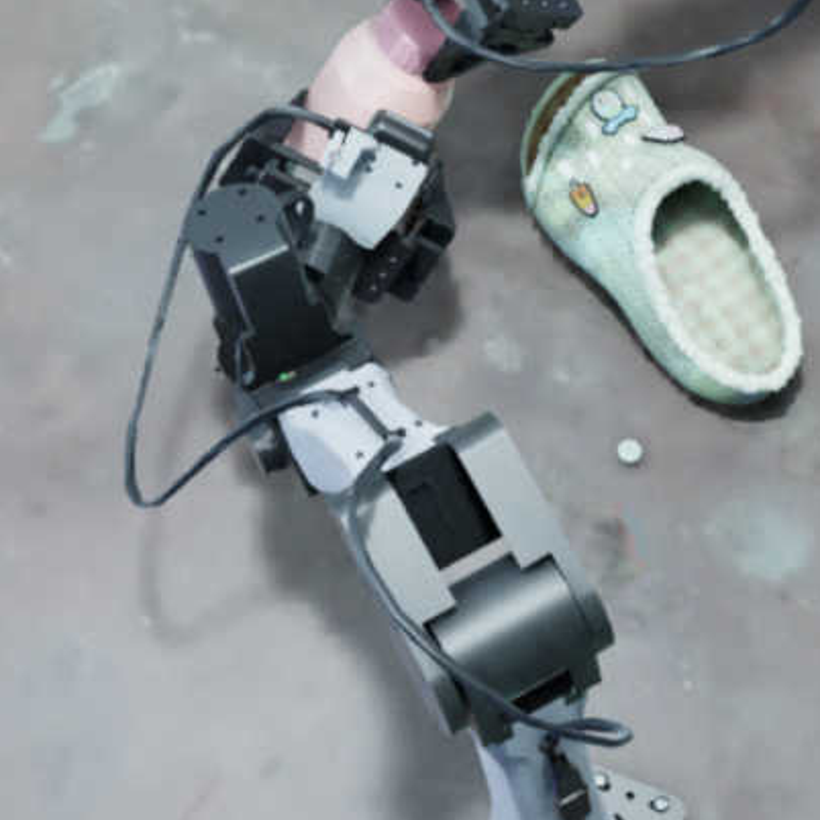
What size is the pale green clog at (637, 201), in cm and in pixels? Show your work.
True size ≈ 26.0 cm
Edges: (543, 93), (791, 379)
Size in the image = √((791 - 543)² + (379 - 93)²) = 379 px
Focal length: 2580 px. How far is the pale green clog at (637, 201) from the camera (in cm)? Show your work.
Depth = focal length × true size / size in the image = 2580 × 26.0 / 379 = 177.0 cm
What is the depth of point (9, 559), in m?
1.650
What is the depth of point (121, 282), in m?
1.732
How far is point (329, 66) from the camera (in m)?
1.594
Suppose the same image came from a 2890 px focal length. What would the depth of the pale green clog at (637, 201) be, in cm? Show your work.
Depth = focal length × true size / size in the image = 2890 × 26.0 / 379 = 198.3 cm
